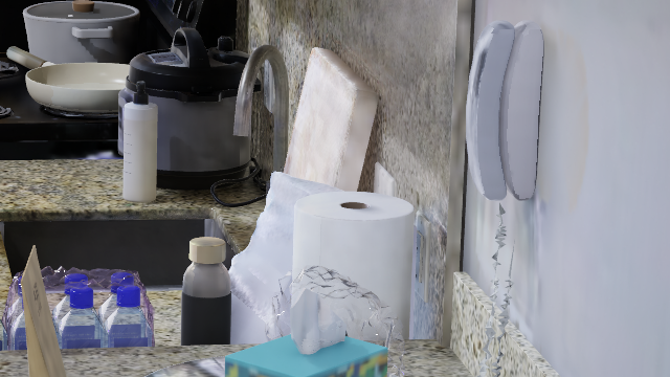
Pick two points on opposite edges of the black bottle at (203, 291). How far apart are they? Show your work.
Real size ≈ 6.6 cm
Opposite edges: (182, 291), (231, 291)
Size in the image = 231 - 182 = 49 px
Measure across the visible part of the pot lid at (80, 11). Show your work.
Real size ≈ 25.3 cm
Opposite edges: (23, 11), (139, 11)
Size in the image = 139 - 23 = 116 px
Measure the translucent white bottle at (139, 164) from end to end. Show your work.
Real size ≈ 18.1 cm
Opposite edges: (139, 202), (141, 104)
Size in the image = √((141 - 139)² + (202 - 104)²) = 98 px
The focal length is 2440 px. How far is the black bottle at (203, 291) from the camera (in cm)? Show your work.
Distance from the camera = focal length × real size / size in the image = 2440 × 6.6 / 49 = 328.7 cm
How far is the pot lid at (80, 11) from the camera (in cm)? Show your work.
Distance from the camera = focal length × real size / size in the image = 2440 × 25.3 / 116 = 532.2 cm
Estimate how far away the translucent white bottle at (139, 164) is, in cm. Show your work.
Distance from the camera = focal length × real size / size in the image = 2440 × 18.1 / 98 = 450.7 cm
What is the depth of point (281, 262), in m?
3.428
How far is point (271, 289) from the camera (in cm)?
341.3
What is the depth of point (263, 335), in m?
3.377
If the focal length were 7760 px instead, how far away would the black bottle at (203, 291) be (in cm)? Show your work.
Distance from the camera = focal length × real size / size in the image = 7760 × 6.6 / 49 = 1045.2 cm
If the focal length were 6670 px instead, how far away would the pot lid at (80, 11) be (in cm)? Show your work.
Distance from the camera = focal length × real size / size in the image = 6670 × 25.3 / 116 = 1454.8 cm
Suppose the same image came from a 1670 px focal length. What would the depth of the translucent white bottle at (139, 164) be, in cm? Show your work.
Distance from the camera = focal length × real size / size in the image = 1670 × 18.1 / 98 = 308.4 cm
